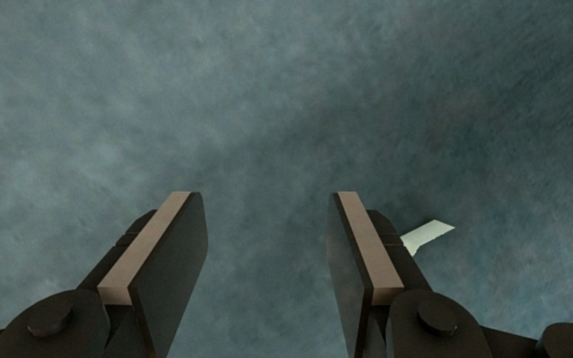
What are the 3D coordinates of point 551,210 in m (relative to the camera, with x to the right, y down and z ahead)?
(0.191, 0.023, 0.211)

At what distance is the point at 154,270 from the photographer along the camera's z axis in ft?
0.179

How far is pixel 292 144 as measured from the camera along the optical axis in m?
0.171

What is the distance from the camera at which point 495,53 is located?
184 millimetres

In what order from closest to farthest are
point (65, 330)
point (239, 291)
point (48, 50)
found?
1. point (65, 330)
2. point (48, 50)
3. point (239, 291)

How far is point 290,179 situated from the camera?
0.174 metres

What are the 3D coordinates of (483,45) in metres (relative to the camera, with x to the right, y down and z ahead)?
(0.122, -0.083, 0.182)

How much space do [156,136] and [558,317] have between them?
0.320 m

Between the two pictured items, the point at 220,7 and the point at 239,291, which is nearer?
the point at 220,7

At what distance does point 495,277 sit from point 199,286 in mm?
207

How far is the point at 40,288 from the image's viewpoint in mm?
160

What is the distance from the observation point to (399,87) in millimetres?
177

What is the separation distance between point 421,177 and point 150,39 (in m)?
0.176

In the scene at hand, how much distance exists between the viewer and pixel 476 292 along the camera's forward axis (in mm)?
212

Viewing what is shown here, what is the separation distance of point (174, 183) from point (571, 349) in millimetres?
161

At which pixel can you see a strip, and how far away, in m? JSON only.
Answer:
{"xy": [430, 229], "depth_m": 0.187}

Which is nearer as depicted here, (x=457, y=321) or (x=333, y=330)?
(x=457, y=321)

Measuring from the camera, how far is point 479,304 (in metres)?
0.214
